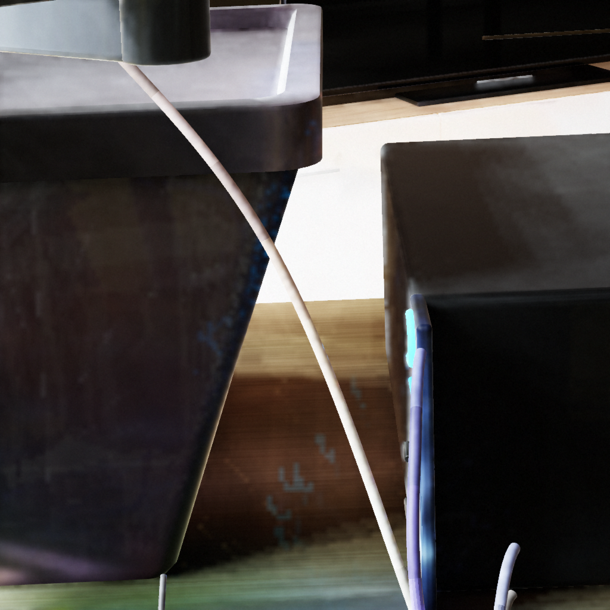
Quick one: depth of pixel (x=242, y=140)? Reply in plain English. Answer: Its depth is about 62.5 centimeters.
Which has more distance from the camera: the purple cord at pixel (x=416, y=460) or pixel (x=556, y=361)? Reply in plain English. Answer: Farther: pixel (x=556, y=361)
Check: pixel (x=386, y=587) nearer than 100 centimeters to camera? Answer: yes
